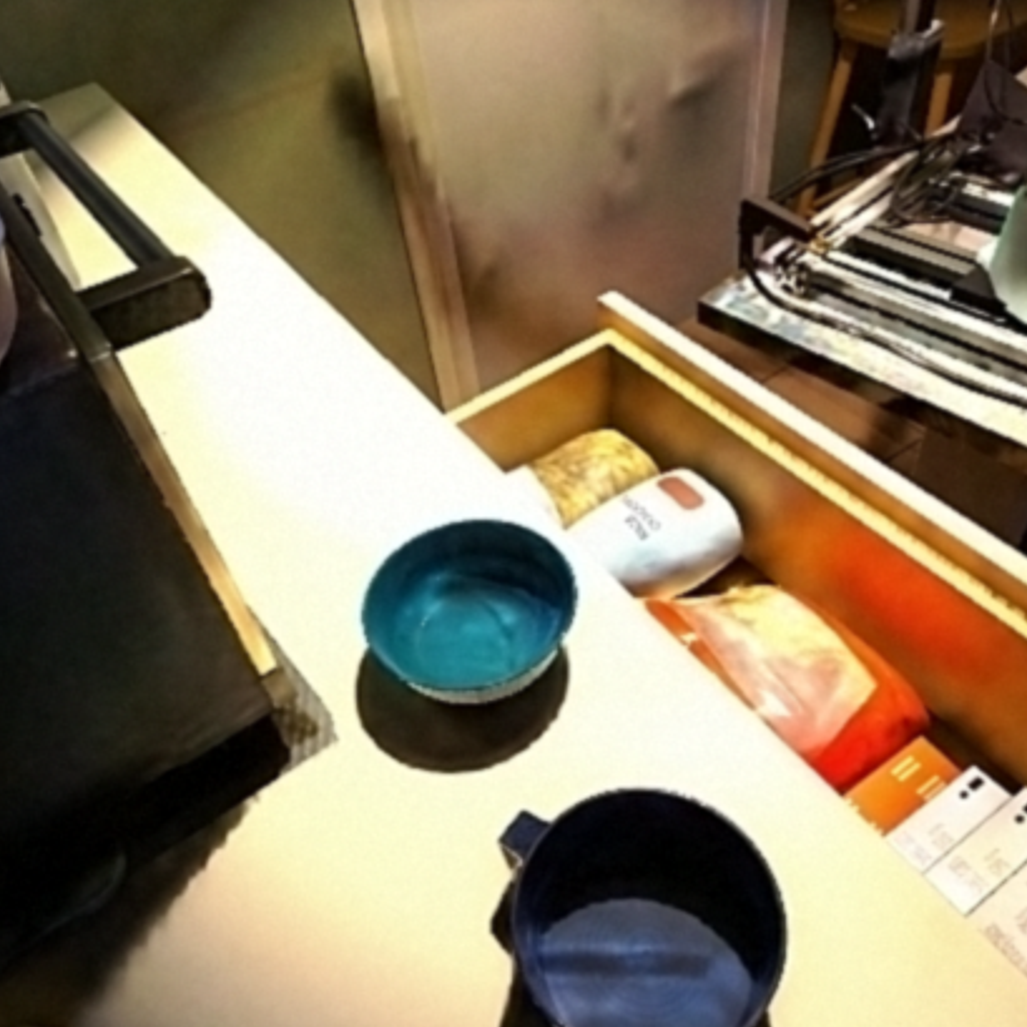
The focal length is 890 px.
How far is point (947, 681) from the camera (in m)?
0.64
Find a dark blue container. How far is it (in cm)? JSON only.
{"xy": [674, 978], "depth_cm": 37.9}
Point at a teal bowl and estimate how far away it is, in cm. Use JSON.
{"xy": [490, 596], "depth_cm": 53.0}
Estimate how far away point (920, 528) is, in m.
0.61
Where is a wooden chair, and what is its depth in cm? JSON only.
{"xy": [877, 18], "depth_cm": 174.8}
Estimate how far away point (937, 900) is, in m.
0.39
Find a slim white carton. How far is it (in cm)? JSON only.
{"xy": [973, 875], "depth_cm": 50.1}
